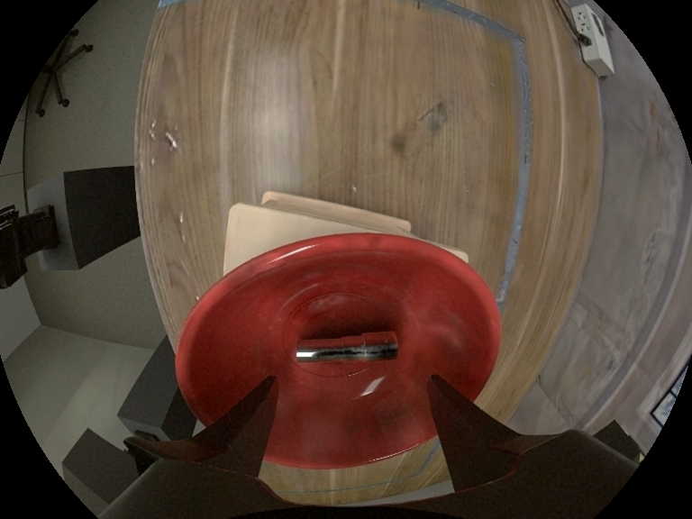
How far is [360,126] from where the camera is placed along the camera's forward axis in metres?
0.212

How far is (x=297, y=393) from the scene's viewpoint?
0.154 meters

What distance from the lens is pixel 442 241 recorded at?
10.47 inches

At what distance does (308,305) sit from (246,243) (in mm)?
49

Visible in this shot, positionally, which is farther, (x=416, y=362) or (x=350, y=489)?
(x=350, y=489)

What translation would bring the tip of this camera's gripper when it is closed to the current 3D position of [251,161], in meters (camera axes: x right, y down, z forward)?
(-0.092, -0.155, 0.095)

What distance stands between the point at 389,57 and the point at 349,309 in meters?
0.241

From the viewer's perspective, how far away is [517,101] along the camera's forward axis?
21.6 centimetres

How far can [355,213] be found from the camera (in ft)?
0.757

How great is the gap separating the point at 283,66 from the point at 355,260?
0.669ft

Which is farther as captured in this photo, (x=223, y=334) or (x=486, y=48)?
(x=486, y=48)

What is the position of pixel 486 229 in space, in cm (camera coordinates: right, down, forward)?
(17.3, -3.7, 27.0)

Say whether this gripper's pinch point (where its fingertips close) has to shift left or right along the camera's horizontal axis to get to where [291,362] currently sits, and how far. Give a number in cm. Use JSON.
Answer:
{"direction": "left", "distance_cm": 4.0}

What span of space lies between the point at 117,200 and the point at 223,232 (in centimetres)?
29.1

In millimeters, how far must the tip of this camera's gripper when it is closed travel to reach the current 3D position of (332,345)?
30

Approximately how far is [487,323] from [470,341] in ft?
0.073

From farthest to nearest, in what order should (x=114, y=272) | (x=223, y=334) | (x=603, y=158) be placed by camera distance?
(x=114, y=272), (x=603, y=158), (x=223, y=334)

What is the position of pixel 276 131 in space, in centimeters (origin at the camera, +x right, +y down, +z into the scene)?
(-6.5, -11.9, 20.2)

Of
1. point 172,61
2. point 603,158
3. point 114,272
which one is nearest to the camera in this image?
point 172,61

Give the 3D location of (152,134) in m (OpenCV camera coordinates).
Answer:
(-0.199, -0.129, 0.177)

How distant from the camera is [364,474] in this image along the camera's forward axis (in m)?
0.468

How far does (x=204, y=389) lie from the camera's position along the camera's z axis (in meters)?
0.097

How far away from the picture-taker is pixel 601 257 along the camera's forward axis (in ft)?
0.977

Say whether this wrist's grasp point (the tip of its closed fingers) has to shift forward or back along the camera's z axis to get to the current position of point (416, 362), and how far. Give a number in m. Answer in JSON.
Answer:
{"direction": "forward", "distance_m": 0.041}

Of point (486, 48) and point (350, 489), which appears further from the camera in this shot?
point (350, 489)

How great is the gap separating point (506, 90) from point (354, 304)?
0.314 m

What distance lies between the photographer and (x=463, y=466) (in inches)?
2.62
